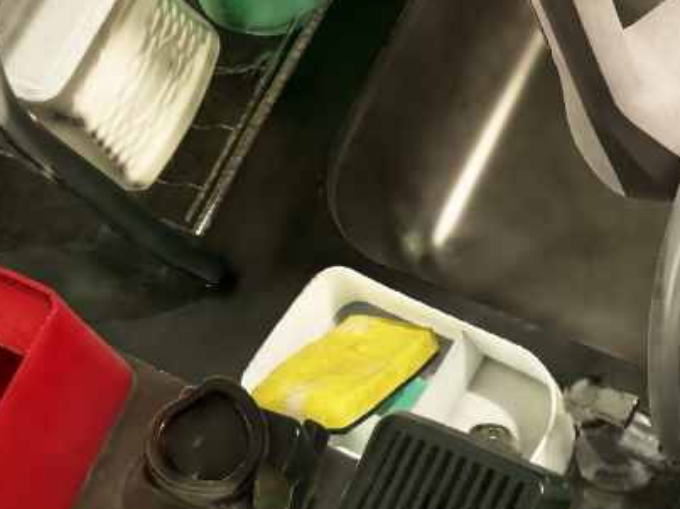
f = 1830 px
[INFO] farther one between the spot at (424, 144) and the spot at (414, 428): The spot at (424, 144)
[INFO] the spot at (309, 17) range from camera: 122 centimetres
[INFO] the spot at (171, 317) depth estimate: 123 centimetres
